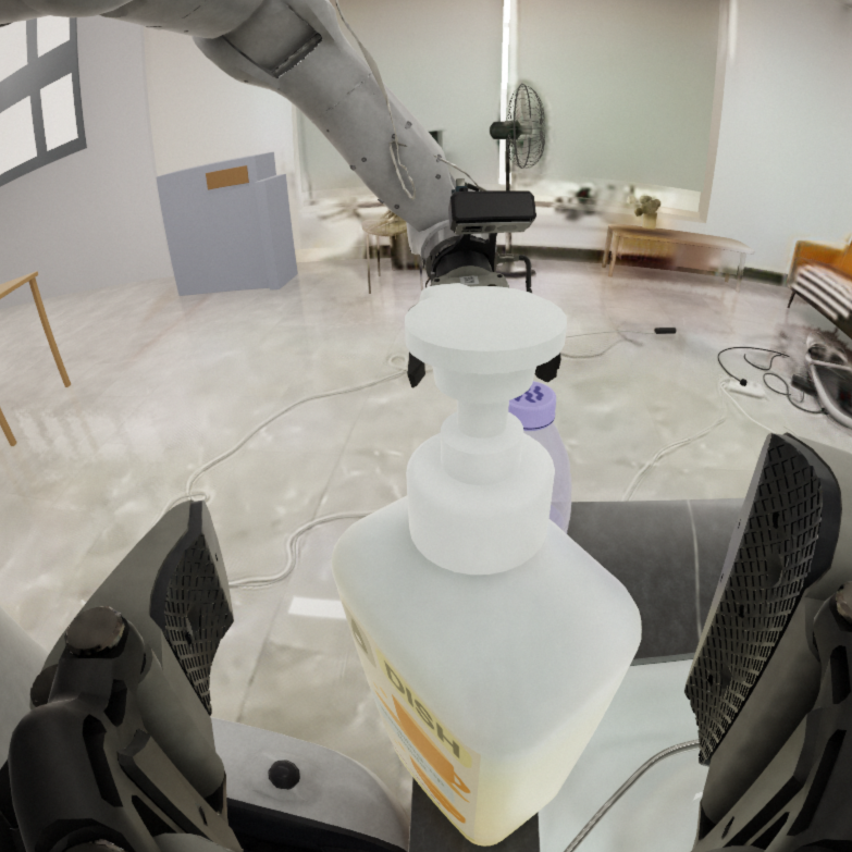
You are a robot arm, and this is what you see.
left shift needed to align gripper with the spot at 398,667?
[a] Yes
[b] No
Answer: [a] Yes
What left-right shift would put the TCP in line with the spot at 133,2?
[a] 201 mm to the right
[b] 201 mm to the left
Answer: [b] 201 mm to the left
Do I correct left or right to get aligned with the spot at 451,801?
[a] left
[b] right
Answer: [a] left
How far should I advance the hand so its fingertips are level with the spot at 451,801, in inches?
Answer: 0.5 in
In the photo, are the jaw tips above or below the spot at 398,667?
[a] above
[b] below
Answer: [a] above
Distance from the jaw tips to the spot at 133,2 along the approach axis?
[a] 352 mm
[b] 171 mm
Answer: [b] 171 mm
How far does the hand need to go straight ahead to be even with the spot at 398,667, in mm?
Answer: 11 mm
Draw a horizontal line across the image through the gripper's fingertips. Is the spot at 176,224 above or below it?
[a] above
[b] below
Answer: [a] above
